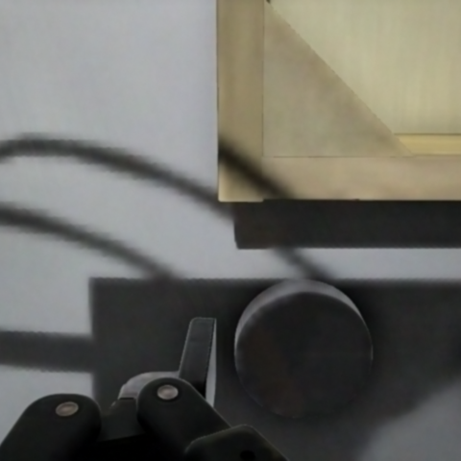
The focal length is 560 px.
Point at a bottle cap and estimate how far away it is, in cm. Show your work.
Pixel: (298, 350)
Endpoints: (303, 279), (303, 417)
Span in pixels = 417 - 279 = 138 px
True span ~ 4.2 cm
Depth = focal length * true span / span in pixels = 560 * 4.2 / 138 = 17.0 cm
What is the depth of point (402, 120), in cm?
15.5
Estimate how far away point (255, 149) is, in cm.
10.6
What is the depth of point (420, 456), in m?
0.19
